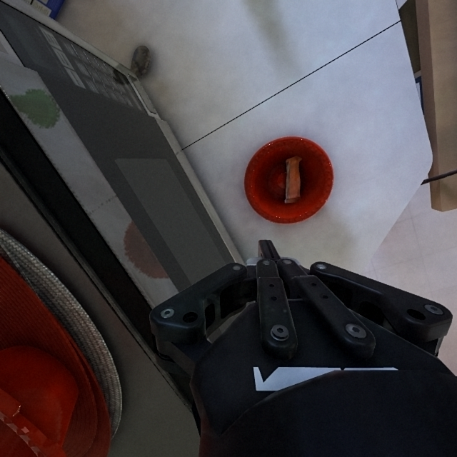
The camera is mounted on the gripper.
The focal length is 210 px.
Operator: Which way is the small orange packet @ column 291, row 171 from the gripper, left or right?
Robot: right
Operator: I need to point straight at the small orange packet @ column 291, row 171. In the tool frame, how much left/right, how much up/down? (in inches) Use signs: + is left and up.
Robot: (-3.6, 2.1)
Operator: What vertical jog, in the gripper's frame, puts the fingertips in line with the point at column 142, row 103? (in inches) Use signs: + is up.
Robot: 6.3
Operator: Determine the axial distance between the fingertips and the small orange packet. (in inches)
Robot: 9.7
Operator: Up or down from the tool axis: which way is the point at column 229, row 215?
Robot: down
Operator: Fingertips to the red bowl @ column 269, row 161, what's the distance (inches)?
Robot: 10.3
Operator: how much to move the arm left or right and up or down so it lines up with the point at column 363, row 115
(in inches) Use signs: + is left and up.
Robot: (-7.9, 5.7)
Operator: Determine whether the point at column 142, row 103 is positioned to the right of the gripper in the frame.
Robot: no
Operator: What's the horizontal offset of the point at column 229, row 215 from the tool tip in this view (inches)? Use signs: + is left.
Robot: 1.0
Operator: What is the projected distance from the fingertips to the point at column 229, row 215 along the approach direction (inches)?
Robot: 11.0
